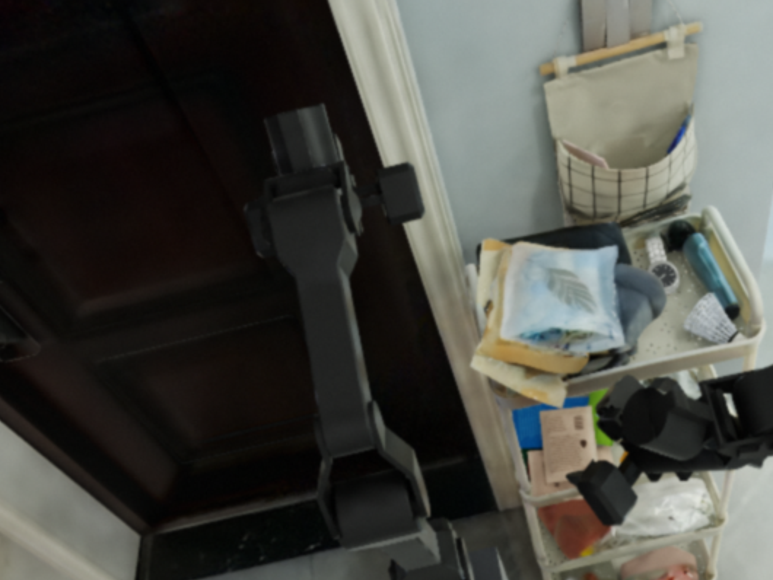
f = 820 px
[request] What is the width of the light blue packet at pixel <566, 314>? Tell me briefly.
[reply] About 14.5 centimeters across.
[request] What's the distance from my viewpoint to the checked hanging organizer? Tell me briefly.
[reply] About 107.8 centimeters.
